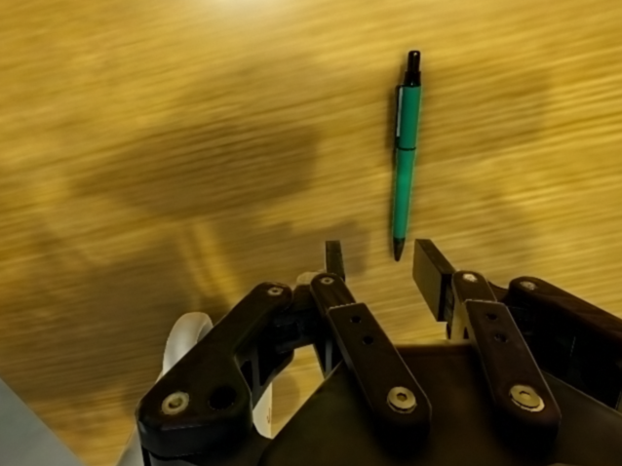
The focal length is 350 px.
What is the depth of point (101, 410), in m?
0.319
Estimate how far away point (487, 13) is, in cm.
18.6
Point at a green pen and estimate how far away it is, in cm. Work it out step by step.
Position in the image: (407, 148)
Edge pixels: (393, 254), (411, 50)
Size in the image = √((411 − 393)² + (254 − 50)²) = 205 px
True size ≈ 13.1 cm
Depth = focal length × true size ÷ size in the image = 350 × 13.1 ÷ 205 = 22.4 cm
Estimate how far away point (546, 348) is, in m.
0.122
